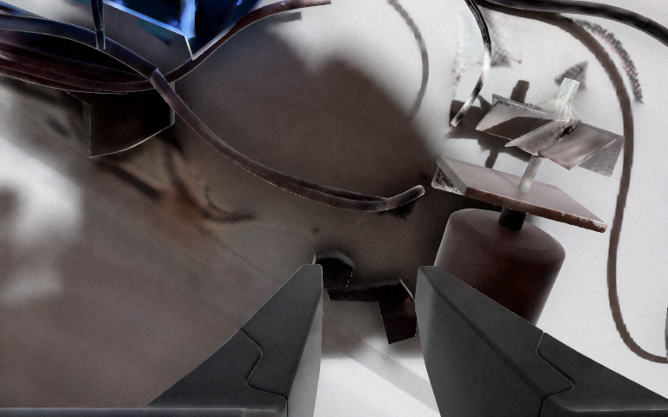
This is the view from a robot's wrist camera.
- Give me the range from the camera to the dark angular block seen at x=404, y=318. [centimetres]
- 17.8 cm.
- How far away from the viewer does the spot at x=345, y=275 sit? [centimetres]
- 16.8 cm.
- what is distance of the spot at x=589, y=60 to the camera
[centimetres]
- 15.2 cm.
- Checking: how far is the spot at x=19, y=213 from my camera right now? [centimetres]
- 14.1 cm.
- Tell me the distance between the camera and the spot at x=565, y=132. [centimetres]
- 13.2 cm.
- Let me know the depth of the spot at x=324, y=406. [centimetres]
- 17.0 cm.
